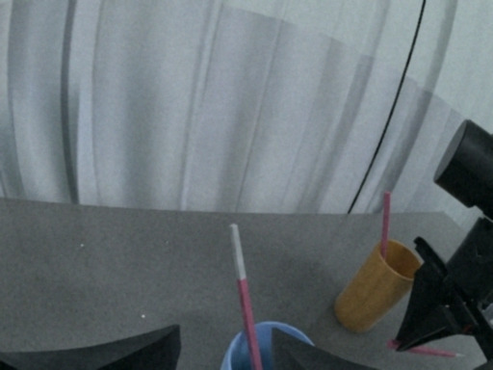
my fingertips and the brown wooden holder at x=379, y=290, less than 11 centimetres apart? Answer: No.
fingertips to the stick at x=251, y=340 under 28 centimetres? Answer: Yes.
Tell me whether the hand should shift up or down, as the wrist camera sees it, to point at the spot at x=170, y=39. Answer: Up.
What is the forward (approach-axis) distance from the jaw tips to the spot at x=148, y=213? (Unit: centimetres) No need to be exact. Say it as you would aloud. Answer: Thirty-five centimetres.
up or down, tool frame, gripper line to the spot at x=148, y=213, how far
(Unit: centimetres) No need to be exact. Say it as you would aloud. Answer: Up: five centimetres.
